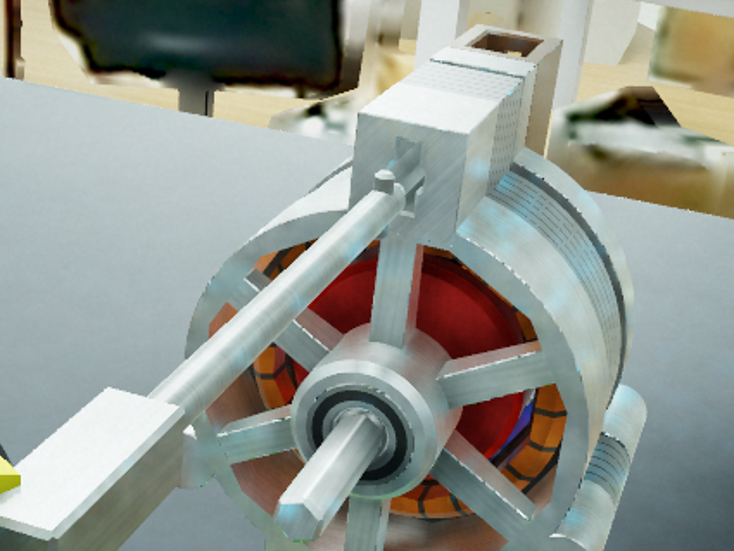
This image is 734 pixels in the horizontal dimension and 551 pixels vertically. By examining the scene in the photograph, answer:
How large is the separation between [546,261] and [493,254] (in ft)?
0.06

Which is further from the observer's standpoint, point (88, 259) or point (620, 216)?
point (620, 216)

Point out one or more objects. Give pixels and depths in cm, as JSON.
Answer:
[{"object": "metal shaft", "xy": [291, 515], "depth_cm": 26.5}]

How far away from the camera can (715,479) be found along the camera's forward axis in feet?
2.06

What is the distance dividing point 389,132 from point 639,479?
14.81 inches

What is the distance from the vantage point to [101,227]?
2.688 feet

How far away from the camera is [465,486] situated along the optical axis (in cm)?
30.9

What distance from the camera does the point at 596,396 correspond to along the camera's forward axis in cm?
30.1

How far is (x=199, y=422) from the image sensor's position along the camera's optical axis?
32.6 cm

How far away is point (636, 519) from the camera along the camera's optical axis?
1.935 feet

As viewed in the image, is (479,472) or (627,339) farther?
(627,339)

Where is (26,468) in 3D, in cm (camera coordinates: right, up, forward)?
(-4.0, -2.3, 16.1)

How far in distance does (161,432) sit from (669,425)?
0.53 metres

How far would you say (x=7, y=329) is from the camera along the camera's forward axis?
690mm

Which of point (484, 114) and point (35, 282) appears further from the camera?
point (35, 282)

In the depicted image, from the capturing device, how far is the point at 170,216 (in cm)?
84.5

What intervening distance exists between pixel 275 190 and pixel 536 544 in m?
0.61

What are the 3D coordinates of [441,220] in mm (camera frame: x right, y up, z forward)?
(16, 12, 288)
